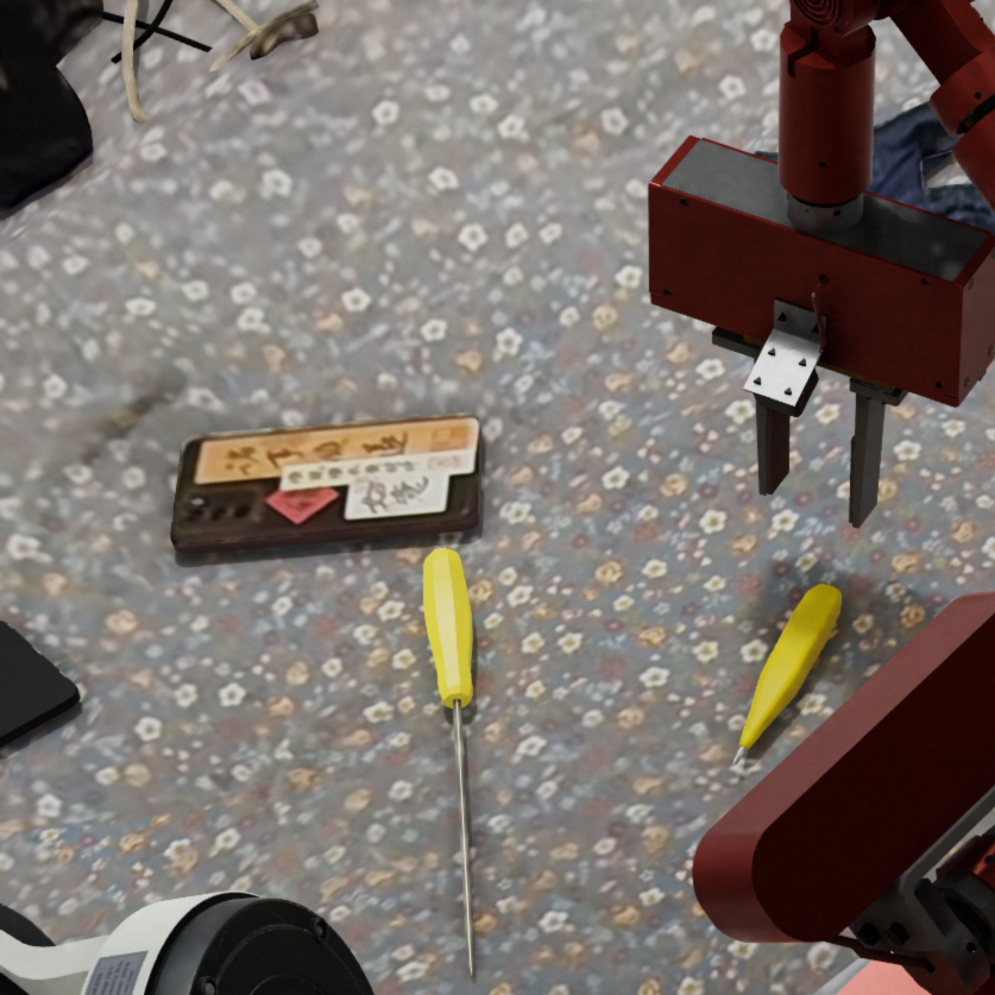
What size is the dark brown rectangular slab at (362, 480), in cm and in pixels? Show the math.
Physical size ≈ 15.7 cm
Edges: (174, 495), (481, 471)
Size in the image = √((481 - 174)² + (495 - 471)²) = 308 px
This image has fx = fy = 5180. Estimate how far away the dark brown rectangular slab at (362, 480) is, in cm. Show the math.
Depth = focal length × physical size / size in the image = 5180 × 15.7 / 308 = 264.0 cm
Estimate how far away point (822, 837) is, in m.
1.633
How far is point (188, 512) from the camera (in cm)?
261.1
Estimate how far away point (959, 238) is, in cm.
238.7
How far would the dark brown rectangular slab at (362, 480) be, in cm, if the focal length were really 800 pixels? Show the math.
Depth = focal length × physical size / size in the image = 800 × 15.7 / 308 = 40.8 cm
